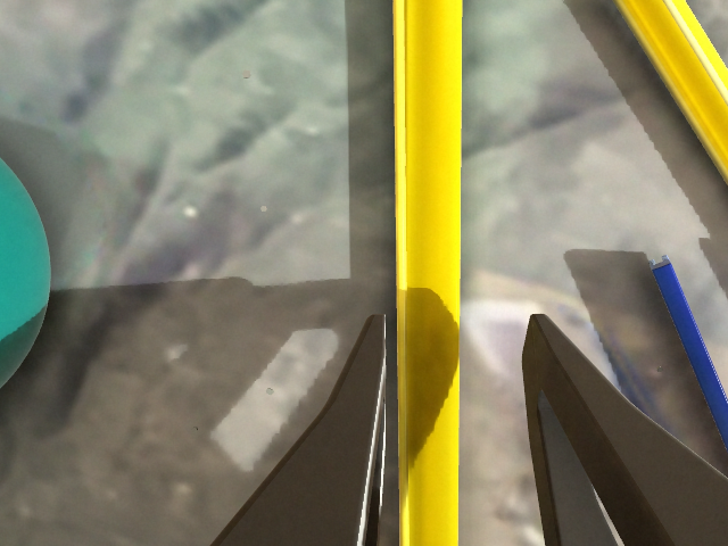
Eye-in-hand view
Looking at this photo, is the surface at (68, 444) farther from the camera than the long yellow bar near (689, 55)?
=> yes
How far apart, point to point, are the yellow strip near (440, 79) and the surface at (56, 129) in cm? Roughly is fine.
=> 9 centimetres
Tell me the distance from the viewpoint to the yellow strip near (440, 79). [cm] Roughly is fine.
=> 14 centimetres
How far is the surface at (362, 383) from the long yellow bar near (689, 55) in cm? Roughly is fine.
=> 10 centimetres
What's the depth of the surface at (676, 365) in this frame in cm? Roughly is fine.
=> 15 centimetres
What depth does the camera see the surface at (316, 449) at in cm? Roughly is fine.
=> 8 centimetres
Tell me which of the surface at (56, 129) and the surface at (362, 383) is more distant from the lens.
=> the surface at (56, 129)
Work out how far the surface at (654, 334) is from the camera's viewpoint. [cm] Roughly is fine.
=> 15 centimetres
